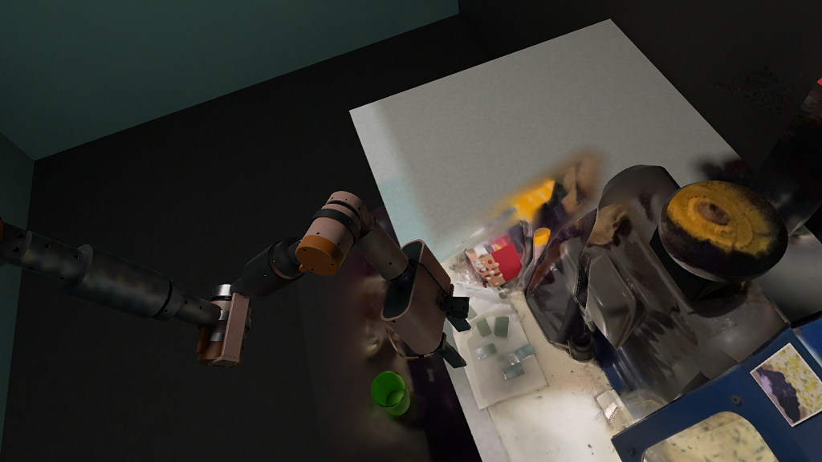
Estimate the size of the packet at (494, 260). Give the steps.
Real size ≈ 10.2 cm
Opposite edges: (476, 271), (525, 244)
Apparent size = √((525 − 476)² + (271 − 244)²) = 56 px
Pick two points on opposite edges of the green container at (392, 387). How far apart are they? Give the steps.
Real size ≈ 8.7 cm
Opposite edges: (372, 398), (407, 389)
Apparent size = √((407 − 372)² + (398 − 389)²) = 36 px
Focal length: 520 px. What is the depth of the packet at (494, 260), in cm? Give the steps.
Distance = focal length × real size ÷ apparent size = 520 × 10.2 ÷ 56 = 94.7 cm
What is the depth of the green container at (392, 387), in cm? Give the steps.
Distance = focal length × real size ÷ apparent size = 520 × 8.7 ÷ 36 = 125.7 cm
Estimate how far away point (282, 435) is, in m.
1.608
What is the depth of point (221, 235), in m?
2.058
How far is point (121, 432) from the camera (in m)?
1.690
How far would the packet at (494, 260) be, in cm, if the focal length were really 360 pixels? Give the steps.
Distance = focal length × real size ÷ apparent size = 360 × 10.2 ÷ 56 = 65.6 cm
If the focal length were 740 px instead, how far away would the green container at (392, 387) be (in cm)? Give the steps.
Distance = focal length × real size ÷ apparent size = 740 × 8.7 ÷ 36 = 178.8 cm
